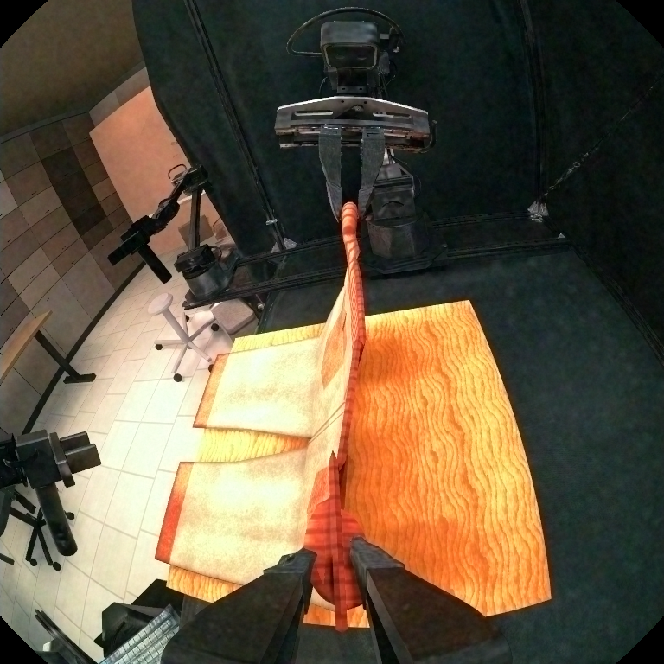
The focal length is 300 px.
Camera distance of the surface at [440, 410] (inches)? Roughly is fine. Around 11 in.
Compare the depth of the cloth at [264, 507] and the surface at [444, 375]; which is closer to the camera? The cloth at [264, 507].
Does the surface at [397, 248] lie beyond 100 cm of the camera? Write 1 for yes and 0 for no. 0
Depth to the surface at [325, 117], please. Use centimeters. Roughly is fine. Around 25 cm.
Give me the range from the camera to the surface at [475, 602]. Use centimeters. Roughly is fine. Around 14 cm.
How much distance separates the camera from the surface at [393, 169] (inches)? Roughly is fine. Around 21 in.
